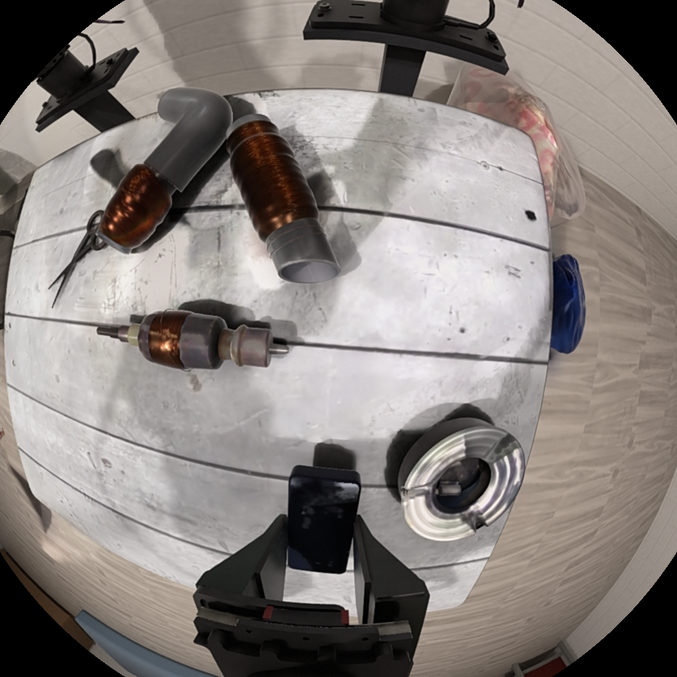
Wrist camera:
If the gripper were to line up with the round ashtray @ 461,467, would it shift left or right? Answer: right
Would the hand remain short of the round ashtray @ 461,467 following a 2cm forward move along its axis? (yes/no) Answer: no
